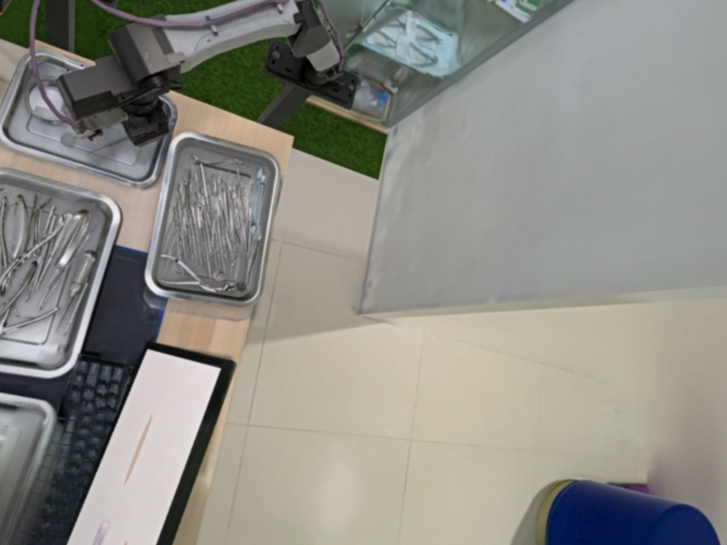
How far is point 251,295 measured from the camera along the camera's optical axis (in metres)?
1.131

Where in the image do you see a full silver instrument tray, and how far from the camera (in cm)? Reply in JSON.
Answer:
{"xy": [244, 300], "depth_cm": 112.3}

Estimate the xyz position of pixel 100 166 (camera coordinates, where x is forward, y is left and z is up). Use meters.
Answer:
(1.046, 0.470, 0.192)

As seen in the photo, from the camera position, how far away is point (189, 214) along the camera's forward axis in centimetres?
109.9

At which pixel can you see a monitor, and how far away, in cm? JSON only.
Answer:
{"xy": [180, 422], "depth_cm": 79.9}

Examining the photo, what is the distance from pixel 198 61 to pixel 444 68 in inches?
46.73

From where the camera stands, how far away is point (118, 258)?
104.9cm

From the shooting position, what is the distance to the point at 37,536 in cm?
94.1

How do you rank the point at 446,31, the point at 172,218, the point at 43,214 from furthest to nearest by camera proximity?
the point at 446,31 → the point at 172,218 → the point at 43,214

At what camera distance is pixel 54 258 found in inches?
39.52

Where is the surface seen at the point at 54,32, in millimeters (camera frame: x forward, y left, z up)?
(1246, 664, 519)

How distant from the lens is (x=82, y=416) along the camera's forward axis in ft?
3.239

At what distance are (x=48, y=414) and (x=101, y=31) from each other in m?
1.318

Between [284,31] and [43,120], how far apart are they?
0.484 m

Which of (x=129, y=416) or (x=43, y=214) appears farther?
(x=43, y=214)

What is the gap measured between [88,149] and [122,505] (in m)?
0.602

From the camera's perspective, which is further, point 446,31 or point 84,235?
point 446,31

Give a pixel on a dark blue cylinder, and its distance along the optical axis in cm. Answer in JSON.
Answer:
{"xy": [628, 544], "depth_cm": 194.9}

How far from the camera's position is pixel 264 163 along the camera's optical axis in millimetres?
1178

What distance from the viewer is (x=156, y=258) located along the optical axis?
1.072 m
